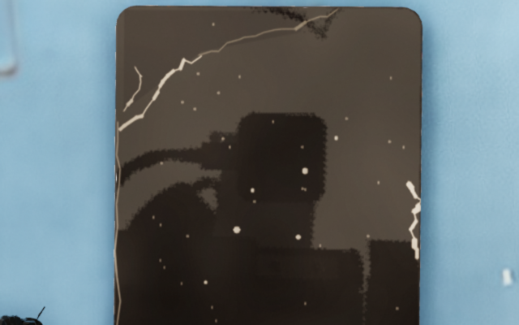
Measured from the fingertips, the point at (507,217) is 3 inches away.
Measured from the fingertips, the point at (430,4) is 4 inches away.
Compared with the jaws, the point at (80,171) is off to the left.
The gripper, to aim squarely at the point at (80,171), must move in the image up.
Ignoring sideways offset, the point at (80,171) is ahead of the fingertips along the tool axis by 1 inch.
